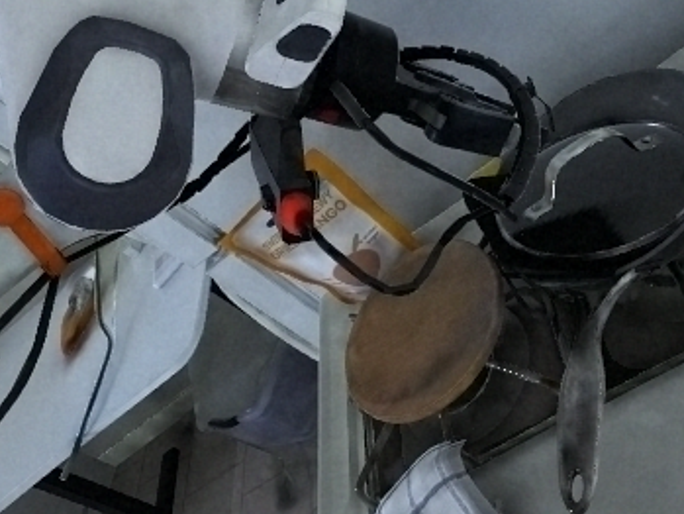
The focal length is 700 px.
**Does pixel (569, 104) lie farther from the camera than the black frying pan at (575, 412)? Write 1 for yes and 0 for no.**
1

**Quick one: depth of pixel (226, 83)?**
It's roughly 40.1cm from the lens.

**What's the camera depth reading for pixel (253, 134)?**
49.2cm, roughly.

